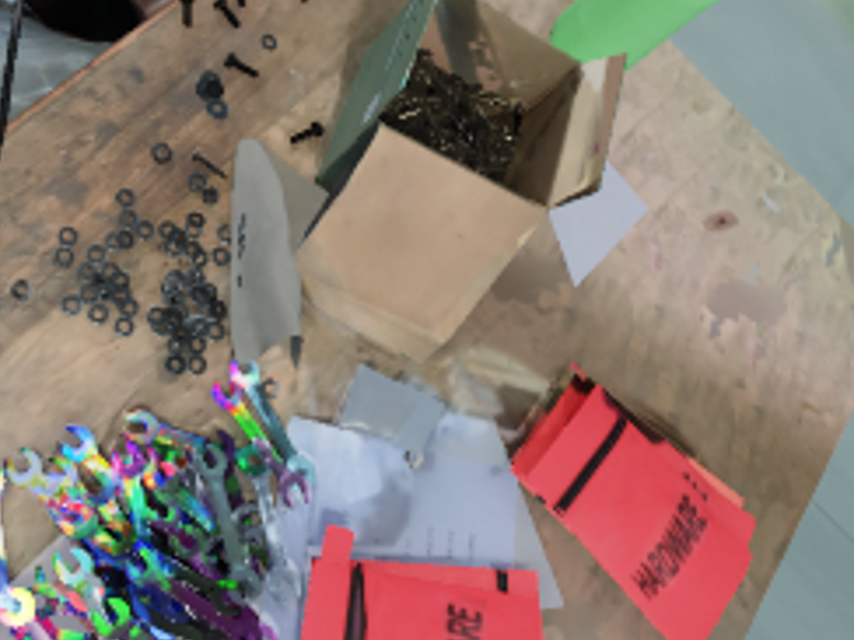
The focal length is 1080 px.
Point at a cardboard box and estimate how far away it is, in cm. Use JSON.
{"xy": [477, 159], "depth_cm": 97.2}
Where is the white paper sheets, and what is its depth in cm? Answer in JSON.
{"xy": [453, 494], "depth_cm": 89.3}
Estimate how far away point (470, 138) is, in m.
0.970
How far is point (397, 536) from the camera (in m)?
0.860
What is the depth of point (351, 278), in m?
0.900
